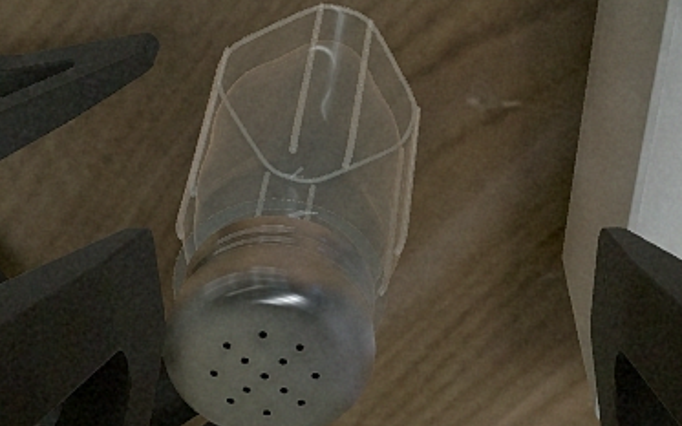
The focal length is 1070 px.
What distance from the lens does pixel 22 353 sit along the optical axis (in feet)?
0.276

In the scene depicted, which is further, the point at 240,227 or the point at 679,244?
the point at 679,244

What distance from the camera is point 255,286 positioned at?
0.541 feet

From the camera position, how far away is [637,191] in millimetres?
196

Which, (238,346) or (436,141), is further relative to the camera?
(436,141)

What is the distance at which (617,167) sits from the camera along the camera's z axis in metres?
0.210

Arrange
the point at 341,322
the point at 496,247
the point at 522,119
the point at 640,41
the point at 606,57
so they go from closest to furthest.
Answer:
the point at 341,322, the point at 640,41, the point at 606,57, the point at 522,119, the point at 496,247

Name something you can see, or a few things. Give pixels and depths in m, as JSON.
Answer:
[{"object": "salt shaker", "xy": [300, 130], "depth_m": 0.196}]

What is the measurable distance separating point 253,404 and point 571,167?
0.121m

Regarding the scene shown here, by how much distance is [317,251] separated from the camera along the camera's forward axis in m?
0.175

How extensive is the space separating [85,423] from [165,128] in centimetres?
16.3

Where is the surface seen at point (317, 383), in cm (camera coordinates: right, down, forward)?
(-0.4, 2.7, 17.2)

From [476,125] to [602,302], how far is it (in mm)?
150

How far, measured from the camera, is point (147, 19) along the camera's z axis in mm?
250

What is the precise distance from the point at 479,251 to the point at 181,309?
12.5 cm

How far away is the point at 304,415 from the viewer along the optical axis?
0.577 feet

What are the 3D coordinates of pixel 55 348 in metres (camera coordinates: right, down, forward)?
(-0.023, 0.011, 0.090)

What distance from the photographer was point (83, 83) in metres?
0.200
